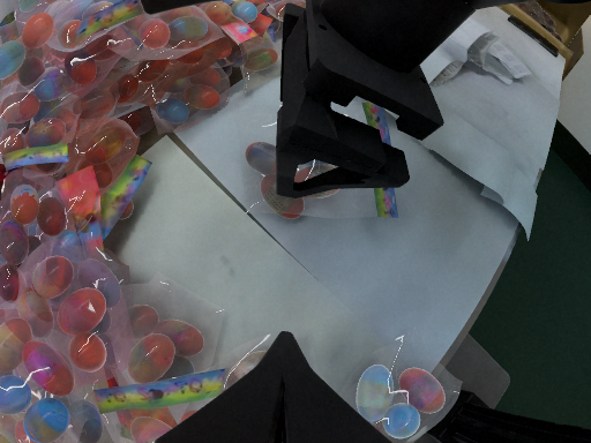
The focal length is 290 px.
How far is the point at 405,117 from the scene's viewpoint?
10.7cm

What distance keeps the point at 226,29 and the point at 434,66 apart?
286mm

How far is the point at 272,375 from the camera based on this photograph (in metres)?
0.067

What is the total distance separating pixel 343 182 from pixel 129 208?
205 millimetres

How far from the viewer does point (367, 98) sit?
99 mm

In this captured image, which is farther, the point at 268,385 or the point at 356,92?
the point at 356,92

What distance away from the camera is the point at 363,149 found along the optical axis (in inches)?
4.47

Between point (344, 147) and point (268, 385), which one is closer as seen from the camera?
point (268, 385)

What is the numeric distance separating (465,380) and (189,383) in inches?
32.90

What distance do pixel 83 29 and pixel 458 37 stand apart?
1.472 feet

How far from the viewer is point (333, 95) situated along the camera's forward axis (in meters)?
0.098

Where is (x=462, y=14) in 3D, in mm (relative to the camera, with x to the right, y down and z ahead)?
(66, -82, 81)

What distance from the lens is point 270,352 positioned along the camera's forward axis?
3.26 inches

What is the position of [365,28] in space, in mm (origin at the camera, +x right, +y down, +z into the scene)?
(28, -77, 95)

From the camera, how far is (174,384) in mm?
162

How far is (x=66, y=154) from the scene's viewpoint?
0.610 ft
